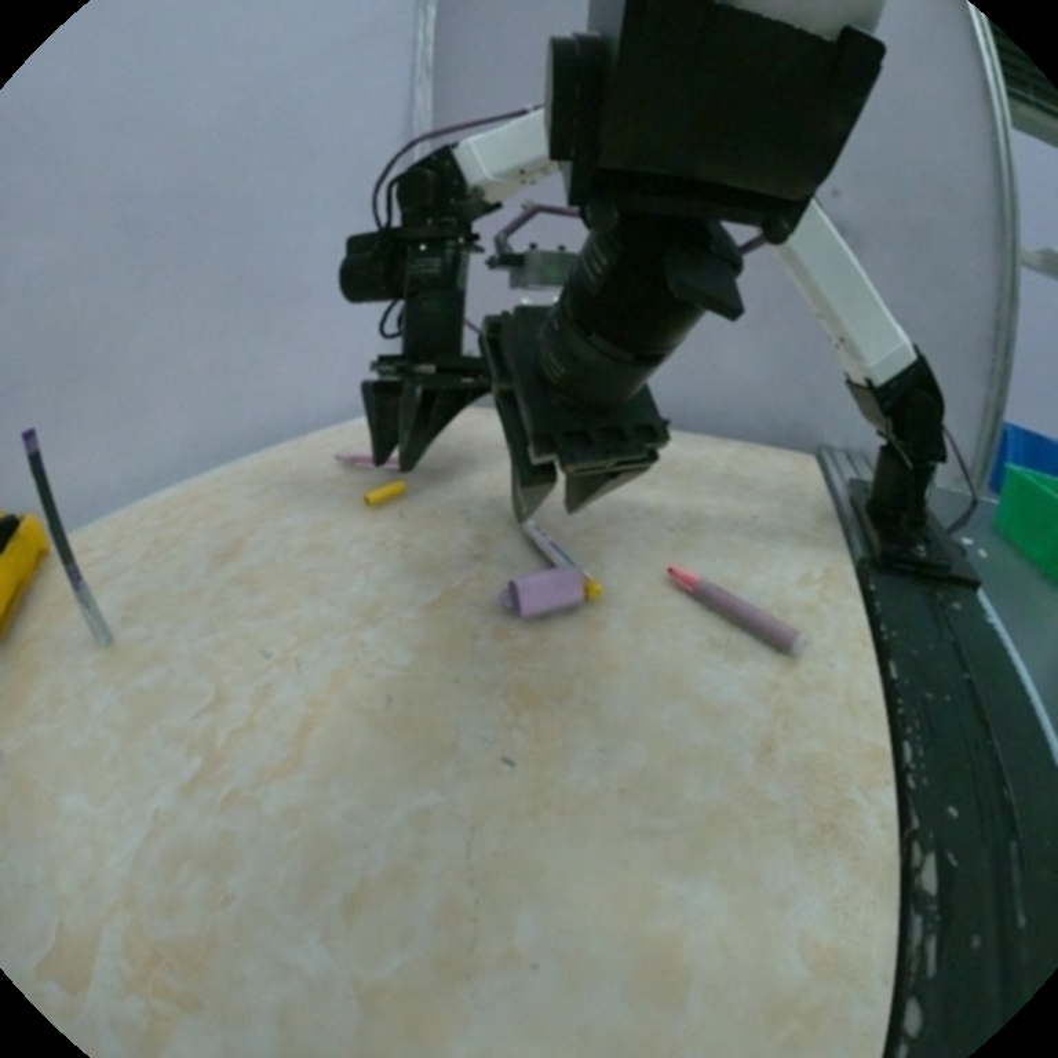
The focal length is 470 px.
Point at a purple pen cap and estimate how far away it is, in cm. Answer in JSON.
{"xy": [532, 598], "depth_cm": 25.3}
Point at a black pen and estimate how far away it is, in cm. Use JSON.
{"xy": [55, 531], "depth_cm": 17.6}
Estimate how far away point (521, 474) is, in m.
0.239
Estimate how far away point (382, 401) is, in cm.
39.8
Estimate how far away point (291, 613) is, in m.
0.259
